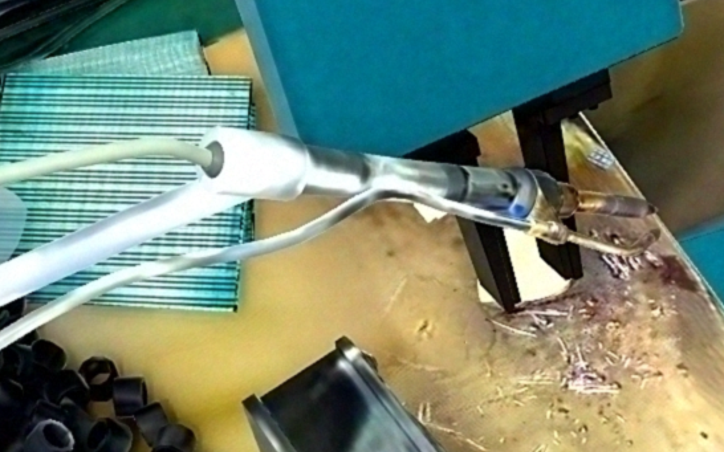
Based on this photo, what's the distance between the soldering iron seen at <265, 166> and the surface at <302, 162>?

Roughly 13 mm.

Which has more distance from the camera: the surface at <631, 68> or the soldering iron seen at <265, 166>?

The surface at <631, 68>.

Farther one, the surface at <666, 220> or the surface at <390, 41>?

The surface at <666, 220>.

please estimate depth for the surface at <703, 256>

Roughly 1142 mm.

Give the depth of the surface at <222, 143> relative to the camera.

Roughly 383 mm.

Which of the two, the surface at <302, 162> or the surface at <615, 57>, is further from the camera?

The surface at <615, 57>.

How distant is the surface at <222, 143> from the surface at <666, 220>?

Roughly 1141 mm.

